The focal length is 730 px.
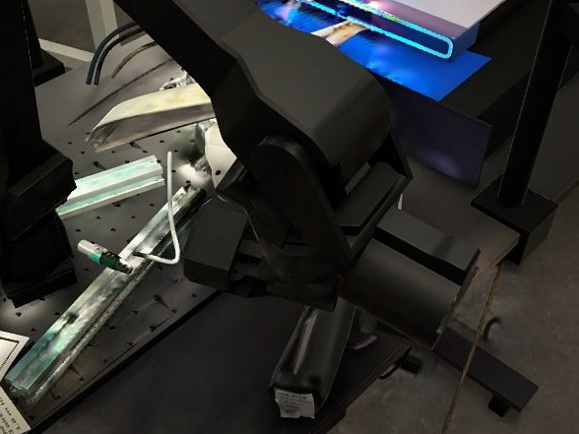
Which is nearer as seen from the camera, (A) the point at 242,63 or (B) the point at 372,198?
(A) the point at 242,63

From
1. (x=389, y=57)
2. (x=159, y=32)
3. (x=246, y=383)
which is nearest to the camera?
(x=159, y=32)

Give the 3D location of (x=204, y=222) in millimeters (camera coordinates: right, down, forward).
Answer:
(-61, 4, 526)

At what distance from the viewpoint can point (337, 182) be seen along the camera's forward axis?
355mm

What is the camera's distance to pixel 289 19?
0.897m

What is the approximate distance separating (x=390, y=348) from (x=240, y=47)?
385mm

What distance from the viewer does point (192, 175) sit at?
812mm

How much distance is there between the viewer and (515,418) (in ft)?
4.888

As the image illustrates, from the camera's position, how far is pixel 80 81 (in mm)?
963

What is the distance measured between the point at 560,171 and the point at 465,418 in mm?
807

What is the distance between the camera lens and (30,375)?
59.4cm

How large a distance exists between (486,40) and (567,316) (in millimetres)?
1011

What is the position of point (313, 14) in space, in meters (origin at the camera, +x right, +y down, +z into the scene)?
(0.030, -0.251, 0.905)

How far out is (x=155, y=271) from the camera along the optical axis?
71.2cm

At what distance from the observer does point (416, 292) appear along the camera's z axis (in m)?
0.380

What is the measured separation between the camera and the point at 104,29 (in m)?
1.951

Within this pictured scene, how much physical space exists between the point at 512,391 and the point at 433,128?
830mm

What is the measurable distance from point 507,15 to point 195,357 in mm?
565

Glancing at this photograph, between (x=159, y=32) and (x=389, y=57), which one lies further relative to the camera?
(x=389, y=57)

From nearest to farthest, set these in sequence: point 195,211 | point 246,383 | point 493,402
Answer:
1. point 246,383
2. point 195,211
3. point 493,402

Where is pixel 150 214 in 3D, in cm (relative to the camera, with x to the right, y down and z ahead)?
(-14.7, -0.3, 76.9)

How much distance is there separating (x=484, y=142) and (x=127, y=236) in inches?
15.06
